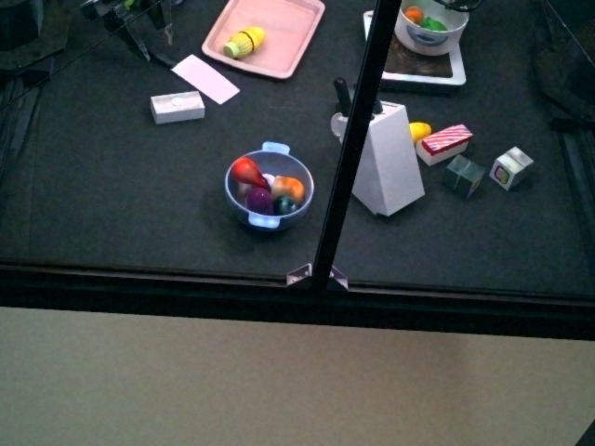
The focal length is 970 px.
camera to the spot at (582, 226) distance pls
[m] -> 1.40 meters
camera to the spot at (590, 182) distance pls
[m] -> 1.45 meters
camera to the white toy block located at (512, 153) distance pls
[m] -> 1.42 meters
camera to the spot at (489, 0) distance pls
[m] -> 1.72 meters
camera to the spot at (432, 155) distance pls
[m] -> 1.42 meters
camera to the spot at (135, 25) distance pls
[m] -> 1.43 meters
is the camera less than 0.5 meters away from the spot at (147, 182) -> no
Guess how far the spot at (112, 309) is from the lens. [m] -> 1.30 meters
